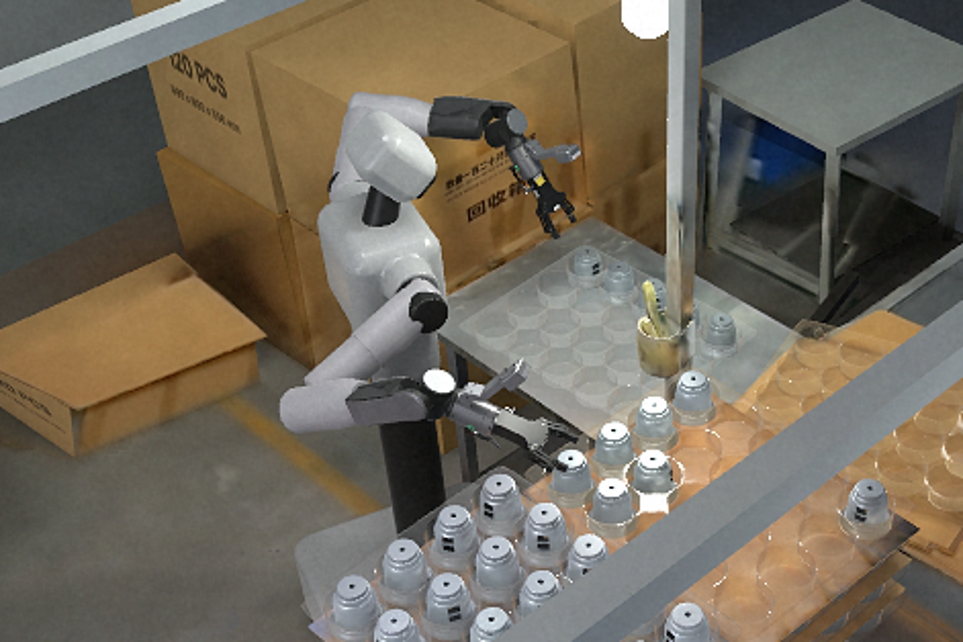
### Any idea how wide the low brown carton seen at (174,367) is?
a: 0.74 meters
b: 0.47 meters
b

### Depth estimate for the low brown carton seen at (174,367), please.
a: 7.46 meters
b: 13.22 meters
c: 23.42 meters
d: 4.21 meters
d

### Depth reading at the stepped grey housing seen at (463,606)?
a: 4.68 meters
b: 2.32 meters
b

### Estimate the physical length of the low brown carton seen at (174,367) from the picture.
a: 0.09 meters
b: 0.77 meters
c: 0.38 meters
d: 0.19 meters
b

